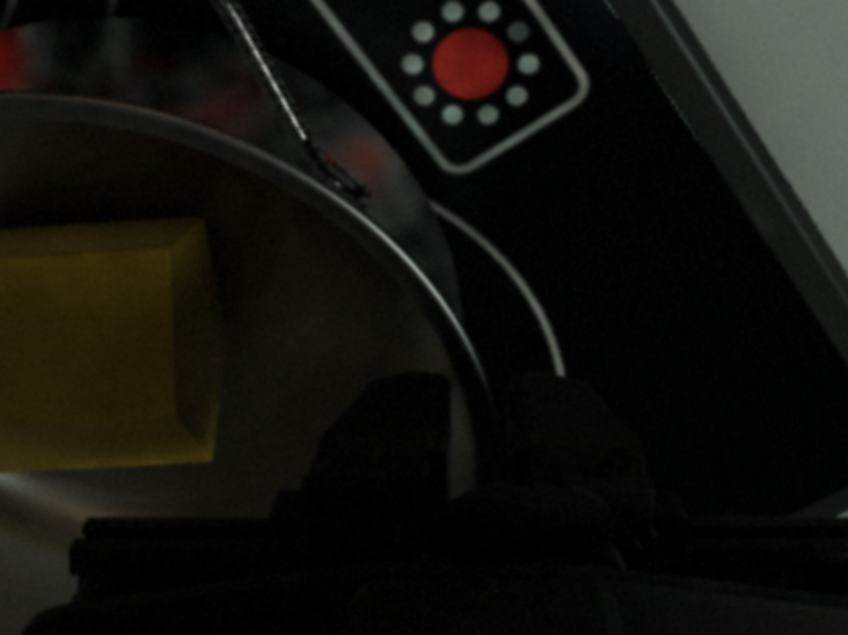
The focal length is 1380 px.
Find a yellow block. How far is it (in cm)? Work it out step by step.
Pixel: (23, 316)
Edges: (63, 225), (77, 469)
Apparent span = sqrt((77 - 63)**2 + (469 - 225)**2) = 244 px
Actual span ~ 3.9 cm
Depth = focal length * actual span / apparent span = 1380 * 3.9 / 244 = 22.1 cm
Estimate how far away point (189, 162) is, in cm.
22.7
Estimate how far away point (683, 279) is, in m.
0.240
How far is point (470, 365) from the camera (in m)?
0.185
